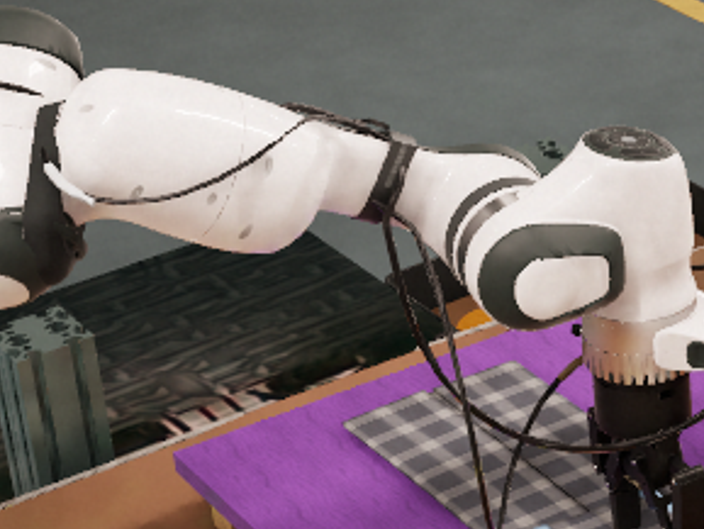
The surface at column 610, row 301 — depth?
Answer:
The surface at column 610, row 301 appears at a camera distance of 2.19 meters.
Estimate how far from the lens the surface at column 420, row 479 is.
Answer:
The camera is separated from the surface at column 420, row 479 by 2.54 meters.
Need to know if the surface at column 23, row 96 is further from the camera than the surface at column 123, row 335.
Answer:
No.
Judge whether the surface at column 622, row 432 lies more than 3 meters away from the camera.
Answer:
No.
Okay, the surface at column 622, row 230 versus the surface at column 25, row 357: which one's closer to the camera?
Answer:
Of the surface at column 25, row 357 and the surface at column 622, row 230, the one nearer the lens is the surface at column 622, row 230.
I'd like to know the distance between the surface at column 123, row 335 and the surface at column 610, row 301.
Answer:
Measured in 3D, the distance from the surface at column 123, row 335 to the surface at column 610, row 301 is 1.35 meters.
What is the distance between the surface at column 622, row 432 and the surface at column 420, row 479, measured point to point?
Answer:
The distance separating the surface at column 622, row 432 and the surface at column 420, row 479 is roughly 0.31 meters.
